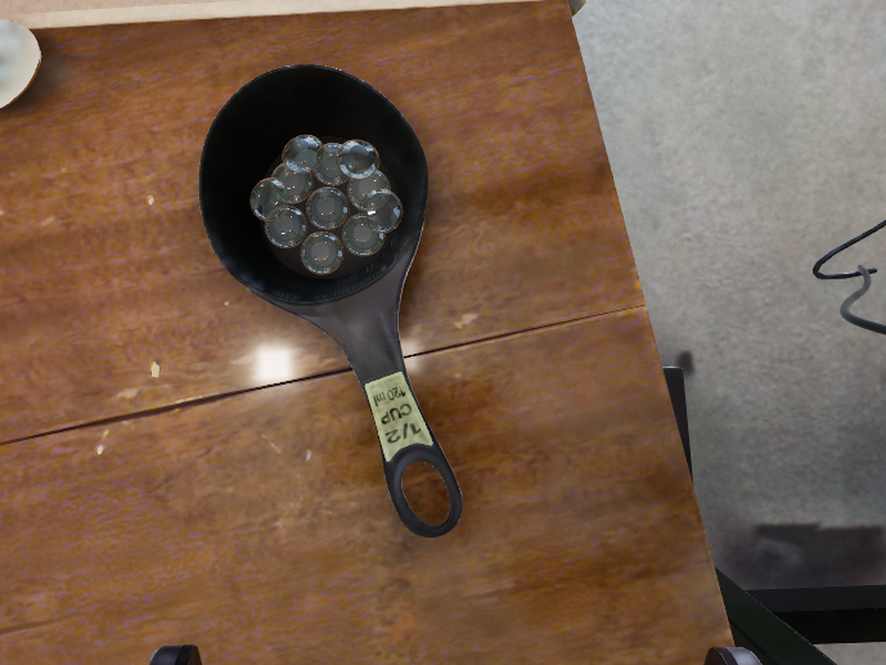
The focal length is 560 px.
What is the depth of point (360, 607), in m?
0.222
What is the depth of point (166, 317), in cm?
23.5
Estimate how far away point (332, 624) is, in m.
0.222
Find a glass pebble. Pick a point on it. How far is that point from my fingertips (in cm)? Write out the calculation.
Where the fingertips would meet: pixel (447, 612), depth ≈ 11.0 cm
Glass pebble: pixel (322, 212), depth ≈ 22.5 cm
Forward = object depth − fingertip depth = 22.5 − 11.0 = 11.5 cm
Right of the fingertips ≈ -4.0 cm
Down from the fingertips ≈ -9.5 cm
Distance = √(forward² + right² + down²) = √(11.5² + (-4.0)² + (-9.5)²) = 15.4 cm
